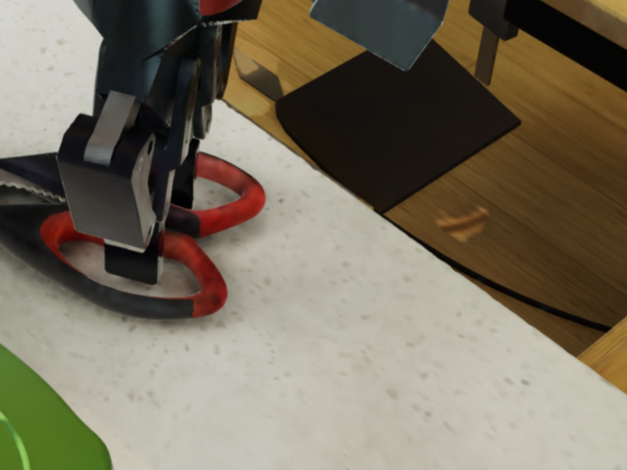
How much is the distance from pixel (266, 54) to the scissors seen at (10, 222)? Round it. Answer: 5 feet.
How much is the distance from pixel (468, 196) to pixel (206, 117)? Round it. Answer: 5 feet.
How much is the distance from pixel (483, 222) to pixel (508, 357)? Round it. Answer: 5 feet.
